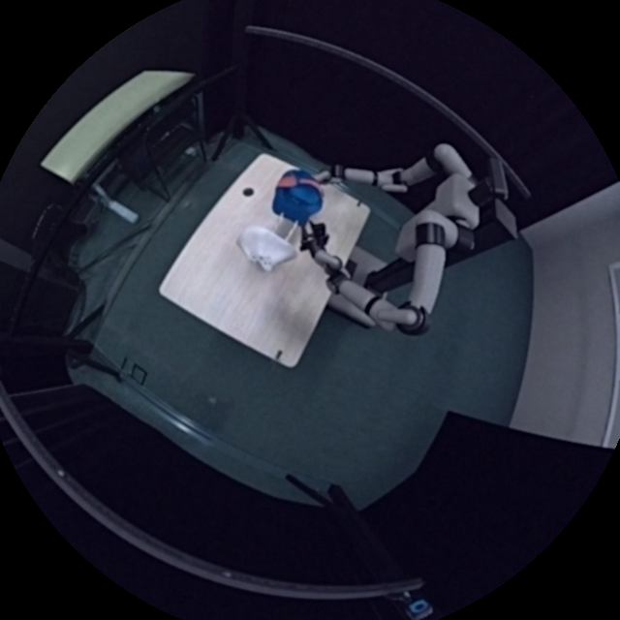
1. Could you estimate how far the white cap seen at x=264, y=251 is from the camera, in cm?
60.7 centimeters
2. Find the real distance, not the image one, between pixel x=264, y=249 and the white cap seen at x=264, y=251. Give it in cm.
0.5 centimeters
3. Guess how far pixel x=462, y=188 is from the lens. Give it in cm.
53.4 centimeters
